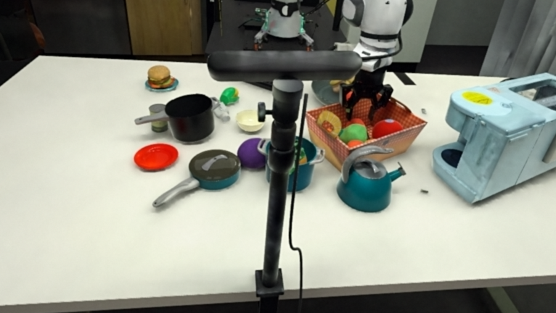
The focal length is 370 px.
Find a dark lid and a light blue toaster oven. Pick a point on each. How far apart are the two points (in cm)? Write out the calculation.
Dark lid: at (208, 169), depth ≈ 79.0 cm
Light blue toaster oven: at (496, 125), depth ≈ 74.4 cm
Gap in the image plane ≈ 60.2 cm
Depth gap = 79.0 − 74.4 = 4.6 cm
Straight-line distance = √(gap in the image plane² + depth gap²) = √(60.2² + 4.6²) = 60.4 cm
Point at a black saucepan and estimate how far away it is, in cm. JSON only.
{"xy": [190, 125], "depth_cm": 88.3}
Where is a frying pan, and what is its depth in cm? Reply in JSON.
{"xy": [187, 186], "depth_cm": 75.6}
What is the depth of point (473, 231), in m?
0.770
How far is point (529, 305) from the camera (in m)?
1.496
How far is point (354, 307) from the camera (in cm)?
140.9
